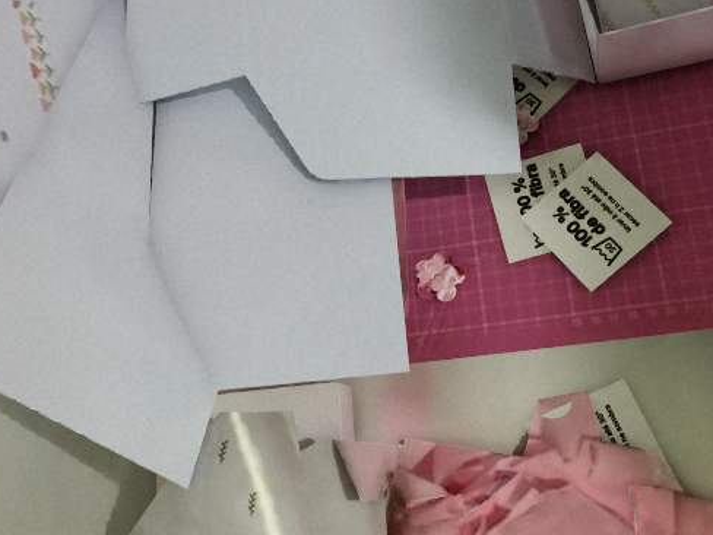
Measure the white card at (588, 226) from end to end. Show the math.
Physical size ≈ 6.0 cm
Endpoints: (557, 257), (632, 185)
Apparent size = sqrt((632 - 557)^2 + (257 - 185)^2) = 104 px
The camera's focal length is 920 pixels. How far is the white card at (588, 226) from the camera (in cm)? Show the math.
Distance = focal length * physical size / apparent size = 920 * 6.0 / 104 = 53.1 cm
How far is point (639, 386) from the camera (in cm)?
50.0
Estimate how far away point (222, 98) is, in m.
0.542
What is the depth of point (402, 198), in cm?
50.1
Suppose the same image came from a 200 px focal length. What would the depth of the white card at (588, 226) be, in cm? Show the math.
Distance = focal length * physical size / apparent size = 200 * 6.0 / 104 = 11.5 cm
